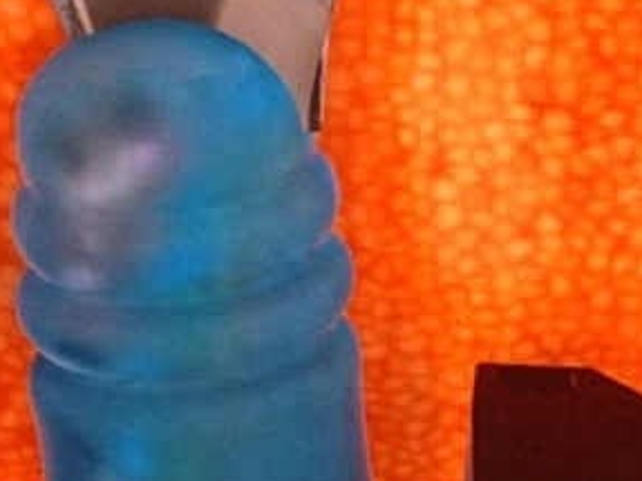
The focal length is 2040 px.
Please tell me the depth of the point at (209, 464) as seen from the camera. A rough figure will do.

approx. 10 cm

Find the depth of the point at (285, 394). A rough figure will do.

approx. 10 cm

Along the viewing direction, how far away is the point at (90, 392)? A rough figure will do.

approx. 10 cm

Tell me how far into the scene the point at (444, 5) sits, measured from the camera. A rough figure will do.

approx. 10 cm

